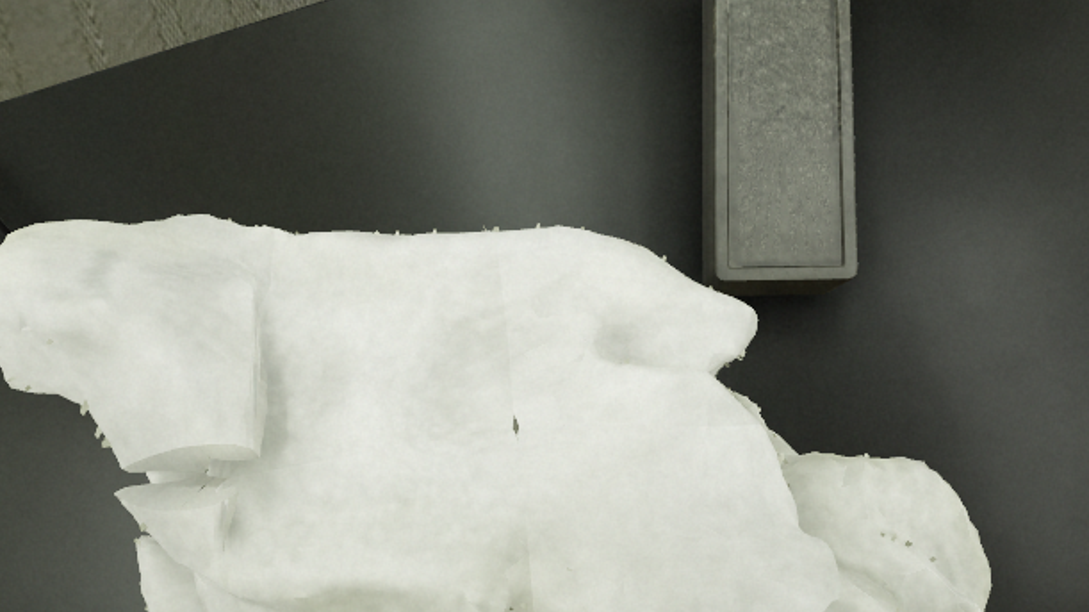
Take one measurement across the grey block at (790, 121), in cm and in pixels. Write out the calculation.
Actual span ≈ 5.4 cm
Edges: (702, 121), (853, 121)
Span in pixels = 853 − 702 = 151 px
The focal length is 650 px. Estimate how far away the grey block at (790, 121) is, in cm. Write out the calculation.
Distance = focal length × actual span / span in pixels = 650 × 5.4 / 151 = 23.2 cm
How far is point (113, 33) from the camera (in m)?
1.04
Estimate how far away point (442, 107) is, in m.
0.27
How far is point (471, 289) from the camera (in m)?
0.11
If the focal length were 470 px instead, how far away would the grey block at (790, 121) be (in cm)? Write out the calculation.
Distance = focal length × actual span / span in pixels = 470 × 5.4 / 151 = 16.8 cm
